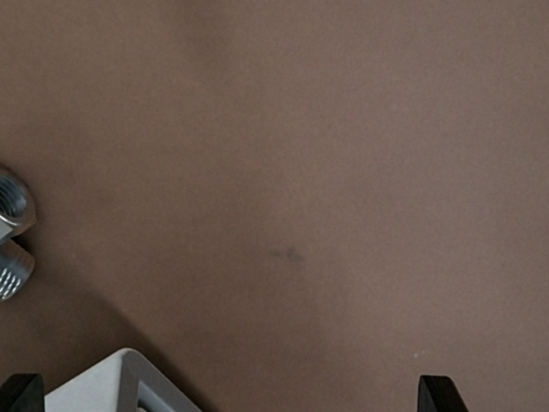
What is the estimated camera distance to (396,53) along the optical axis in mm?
235

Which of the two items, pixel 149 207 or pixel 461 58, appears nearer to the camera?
pixel 461 58

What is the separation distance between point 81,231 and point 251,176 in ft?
0.23

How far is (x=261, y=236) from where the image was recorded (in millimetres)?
269

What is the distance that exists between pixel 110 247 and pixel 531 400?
0.21 meters

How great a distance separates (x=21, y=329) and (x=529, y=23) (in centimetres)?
22.9

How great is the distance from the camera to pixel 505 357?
312 mm

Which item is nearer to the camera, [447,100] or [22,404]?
[22,404]

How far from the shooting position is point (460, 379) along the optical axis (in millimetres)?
317

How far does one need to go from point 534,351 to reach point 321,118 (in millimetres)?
156

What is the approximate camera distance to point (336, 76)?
0.24m

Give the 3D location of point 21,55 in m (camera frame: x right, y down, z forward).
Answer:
(-0.084, -0.050, 0.225)

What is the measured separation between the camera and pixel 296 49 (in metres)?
0.23

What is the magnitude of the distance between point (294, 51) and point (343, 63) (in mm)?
18

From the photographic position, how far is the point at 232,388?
0.31 m

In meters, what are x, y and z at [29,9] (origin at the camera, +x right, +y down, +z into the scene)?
(-0.079, -0.063, 0.217)

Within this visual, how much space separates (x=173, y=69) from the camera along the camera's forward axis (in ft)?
0.76

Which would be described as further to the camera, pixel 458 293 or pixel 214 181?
pixel 458 293

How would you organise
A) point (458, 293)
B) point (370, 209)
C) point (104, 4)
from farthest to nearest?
point (458, 293), point (370, 209), point (104, 4)

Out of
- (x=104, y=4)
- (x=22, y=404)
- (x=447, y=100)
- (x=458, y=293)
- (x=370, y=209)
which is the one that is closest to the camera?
(x=22, y=404)

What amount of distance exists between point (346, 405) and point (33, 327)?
14.4 centimetres

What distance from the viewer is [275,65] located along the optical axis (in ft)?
0.77

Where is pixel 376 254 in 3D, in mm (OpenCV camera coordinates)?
(42, 19, 277)
